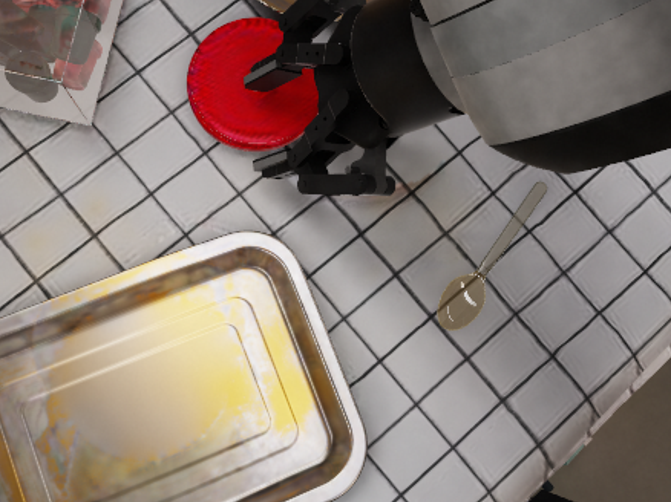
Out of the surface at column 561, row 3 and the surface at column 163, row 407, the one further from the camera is the surface at column 163, row 407.
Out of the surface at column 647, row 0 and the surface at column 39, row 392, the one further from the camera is the surface at column 39, row 392.
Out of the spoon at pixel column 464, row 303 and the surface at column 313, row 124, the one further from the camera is the spoon at pixel column 464, row 303.
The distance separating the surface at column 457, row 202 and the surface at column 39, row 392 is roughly 0.312 metres.
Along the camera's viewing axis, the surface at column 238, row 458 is 0.488 metres out.
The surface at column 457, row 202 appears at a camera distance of 0.534 metres.
